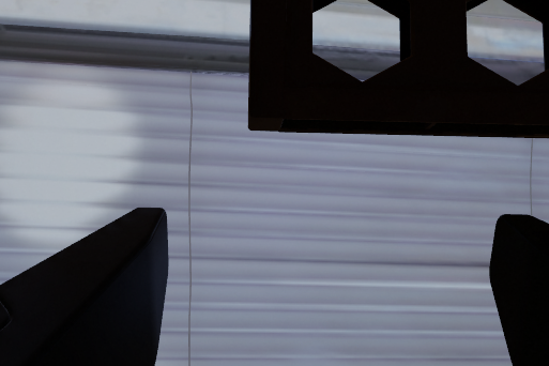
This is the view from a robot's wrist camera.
required lateral move for pixel [432, 11] - Right
TCP correction for pixel [274, 27] - 0.3in left; 0.6in up
remaining stroke from the gripper tips to pixel [274, 27] - 2.8in
alignment offset from the tool axis to pixel [334, 84] - 0.2in right; 0.2in up
pixel [334, 84] approach depth from fingertips - 2.6in
